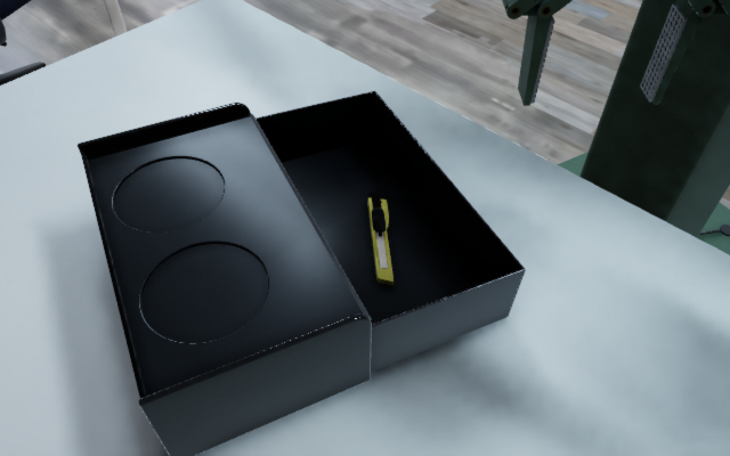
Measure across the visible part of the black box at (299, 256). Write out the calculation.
True size ~ 26.9 cm
Edge pixels: (117, 304), (475, 210)
Size in pixels = sqrt((475 - 117)**2 + (304 - 210)**2) = 370 px
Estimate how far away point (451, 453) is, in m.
0.393
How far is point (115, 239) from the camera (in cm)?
42.3
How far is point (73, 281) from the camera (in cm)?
48.7
